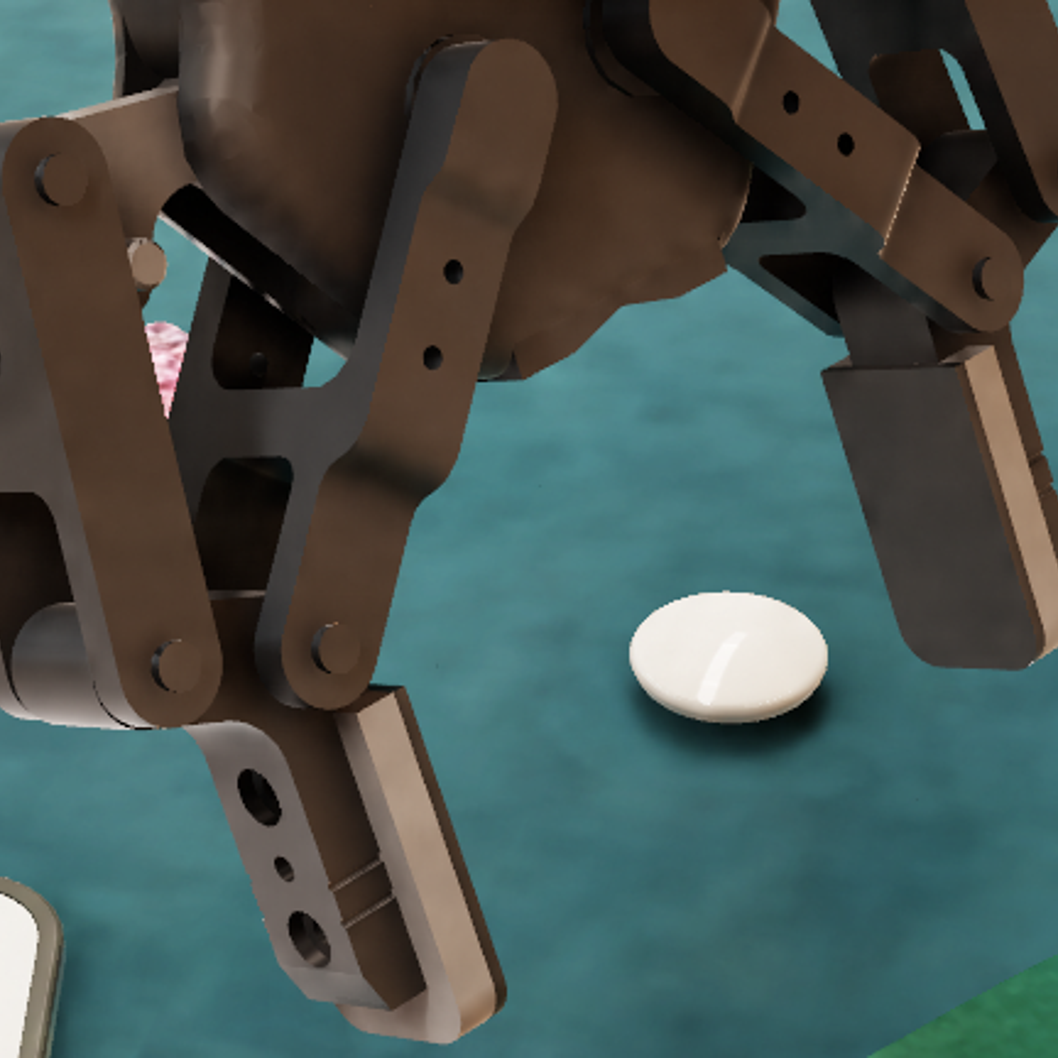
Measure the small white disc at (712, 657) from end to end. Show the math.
Real span ~ 3.0 cm
Endpoints: (630, 657), (827, 657)
Span in pixels = 827 - 630 = 197 px
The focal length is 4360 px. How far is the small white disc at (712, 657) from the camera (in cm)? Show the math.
Depth = focal length * real span / span in pixels = 4360 * 3.0 / 197 = 66.4 cm
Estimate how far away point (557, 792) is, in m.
0.640
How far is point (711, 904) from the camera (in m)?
0.619
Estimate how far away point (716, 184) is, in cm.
46.4
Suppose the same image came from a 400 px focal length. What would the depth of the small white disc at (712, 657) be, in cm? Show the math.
Depth = focal length * real span / span in pixels = 400 * 3.0 / 197 = 6.1 cm
